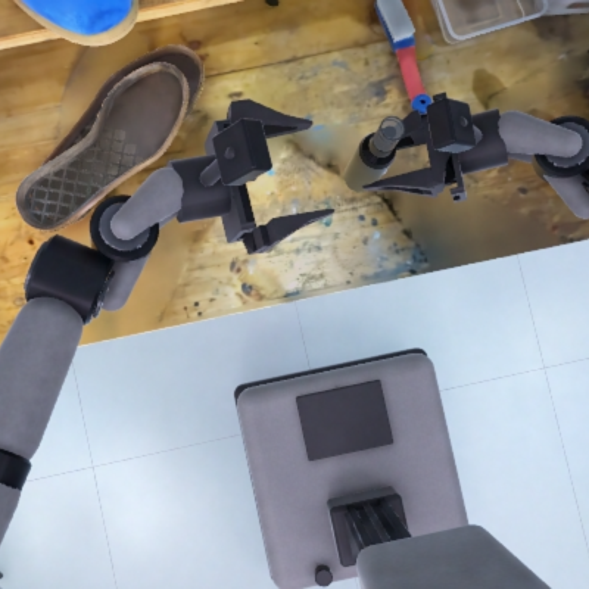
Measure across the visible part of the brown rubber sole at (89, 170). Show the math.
Physical size ~ 25.8 cm
Endpoints: (34, 228), (182, 75)
Apparent size = sqrt((182 - 34)**2 + (228 - 75)**2) = 213 px
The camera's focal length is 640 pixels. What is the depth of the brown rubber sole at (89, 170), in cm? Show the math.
Distance from the camera = focal length * physical size / apparent size = 640 * 25.8 / 213 = 77.5 cm
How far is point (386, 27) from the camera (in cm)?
80.1
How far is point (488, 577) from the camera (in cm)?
62.9
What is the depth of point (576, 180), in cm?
60.3
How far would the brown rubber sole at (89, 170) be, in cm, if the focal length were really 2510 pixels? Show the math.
Distance from the camera = focal length * physical size / apparent size = 2510 * 25.8 / 213 = 304.0 cm
